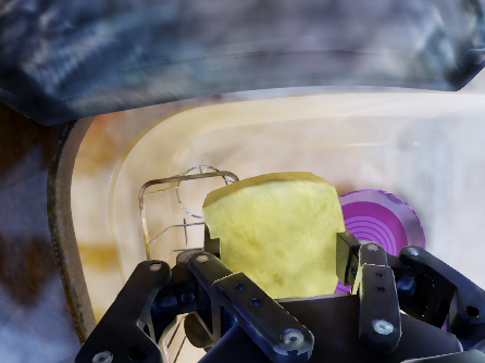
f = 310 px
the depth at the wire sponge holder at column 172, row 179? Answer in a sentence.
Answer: Relative to the camera, the wire sponge holder at column 172, row 179 sits at a depth of 206 millimetres.
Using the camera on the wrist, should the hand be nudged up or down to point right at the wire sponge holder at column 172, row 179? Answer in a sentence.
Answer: As shown by the wrist cam, the gripper reaches the wire sponge holder at column 172, row 179 in aim by moving up.
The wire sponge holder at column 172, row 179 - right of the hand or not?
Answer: No
